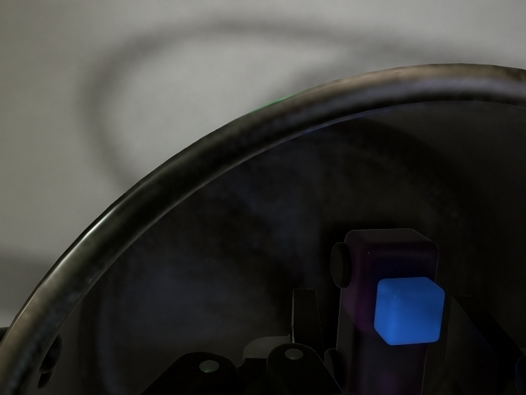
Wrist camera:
Given the gripper's current pointing direction, how far ahead of the fingertips is the point at (464, 273)? Report lengths in mm.

22 mm

In gripper coordinates, how is the point at (346, 62) offset from the fingertips?
Options: left: 11 mm; up: 77 mm; forward: 14 mm | left: 11 mm; down: 77 mm; forward: 14 mm

left: 11 mm; up: 77 mm; forward: 14 mm

Determine whether the gripper is lined up with the point at (322, 202) to a tolerance of 20 mm.
Options: No | Yes

No

lateral delta fingertips to the point at (464, 273)
Options: left: 33 mm | right: 33 mm

right: 33 mm

how far ahead of the gripper tips is the point at (322, 202) along its axis
Report lengths in mm.

9 mm

